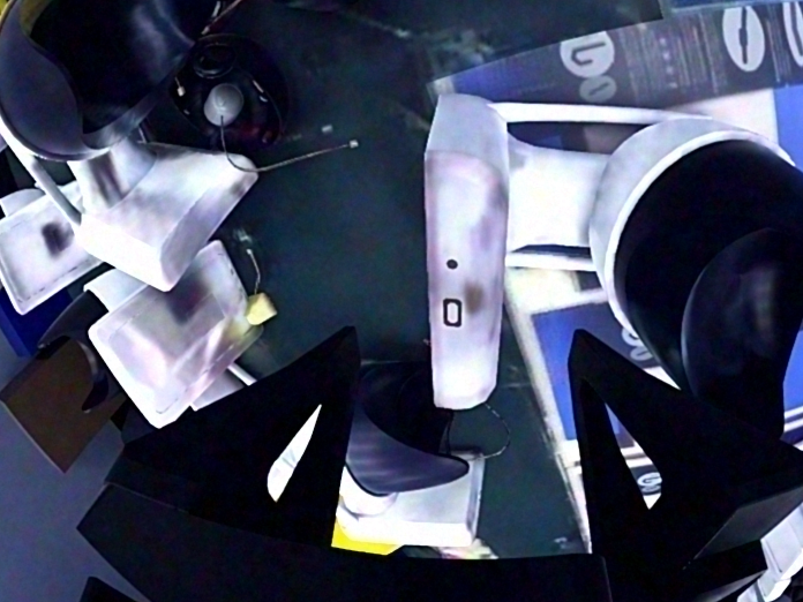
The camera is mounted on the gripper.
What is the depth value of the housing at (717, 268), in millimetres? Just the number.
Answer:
144
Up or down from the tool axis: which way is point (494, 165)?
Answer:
up
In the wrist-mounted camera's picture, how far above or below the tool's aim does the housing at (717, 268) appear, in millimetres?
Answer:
up by 6
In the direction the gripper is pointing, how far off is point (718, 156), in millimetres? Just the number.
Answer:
45
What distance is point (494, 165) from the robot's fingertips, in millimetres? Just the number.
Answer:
53
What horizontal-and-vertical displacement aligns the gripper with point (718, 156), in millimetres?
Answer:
right by 97 and up by 49
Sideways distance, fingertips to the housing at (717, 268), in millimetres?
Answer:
right by 102
